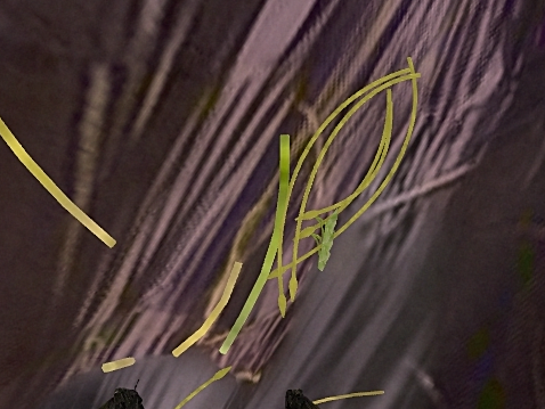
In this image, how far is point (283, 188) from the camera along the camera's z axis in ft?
1.19

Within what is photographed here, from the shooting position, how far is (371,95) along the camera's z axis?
374mm

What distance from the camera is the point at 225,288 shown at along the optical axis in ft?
1.24

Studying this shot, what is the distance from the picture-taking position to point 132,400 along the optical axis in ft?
0.26

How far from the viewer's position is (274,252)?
1.223 feet
